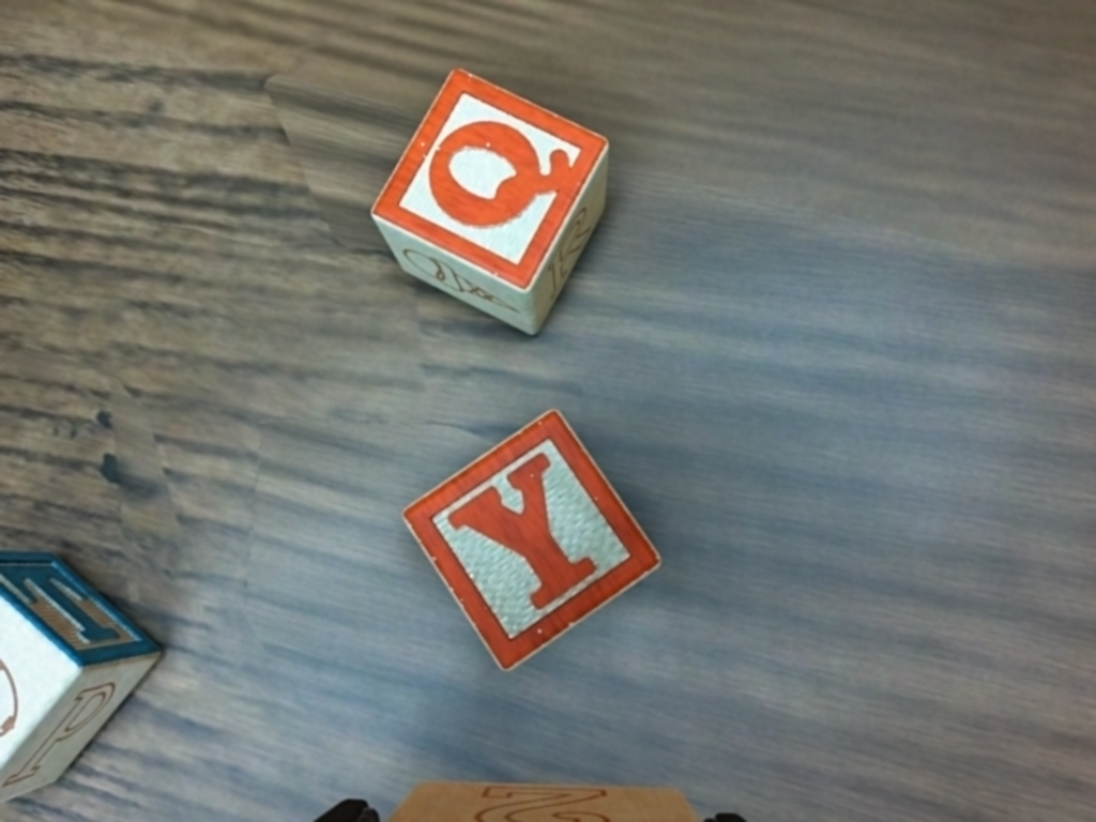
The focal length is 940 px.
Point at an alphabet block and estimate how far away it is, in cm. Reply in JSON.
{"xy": [500, 223], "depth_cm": 15.4}
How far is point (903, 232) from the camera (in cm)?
18.4
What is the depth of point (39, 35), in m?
0.20
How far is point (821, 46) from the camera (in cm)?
19.1
